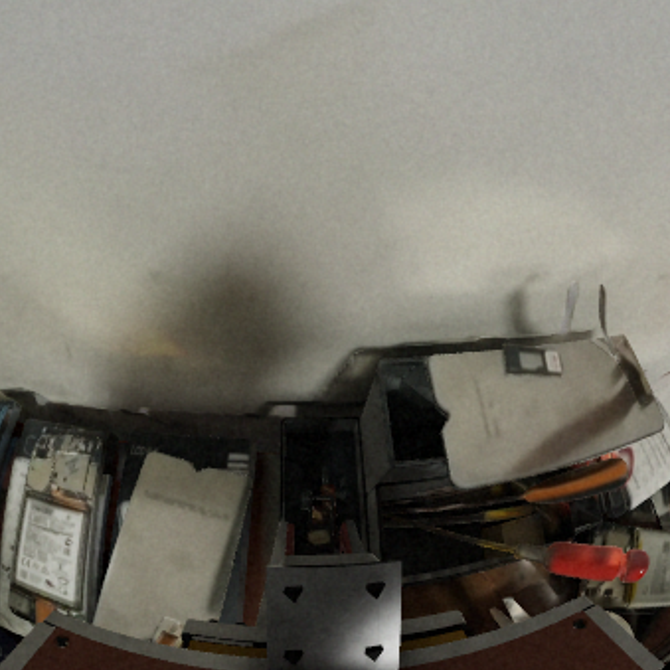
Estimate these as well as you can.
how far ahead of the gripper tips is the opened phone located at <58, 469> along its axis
Still 4.7 cm.
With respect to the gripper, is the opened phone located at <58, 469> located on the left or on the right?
Confirmed: left.
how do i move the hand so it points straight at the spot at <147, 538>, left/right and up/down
9.7 cm to the left and 2.8 cm down to line up with the spot at <147, 538>.
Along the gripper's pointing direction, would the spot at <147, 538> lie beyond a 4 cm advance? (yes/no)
No.
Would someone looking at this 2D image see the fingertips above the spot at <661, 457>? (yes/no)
No.
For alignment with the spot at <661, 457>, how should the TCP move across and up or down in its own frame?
The in-plane displacement from the gripper axis to the spot at <661, 457> amounts to 28.4 cm to the right and 1.9 cm down.
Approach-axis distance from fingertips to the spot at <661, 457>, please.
About 2.7 cm, forward only.
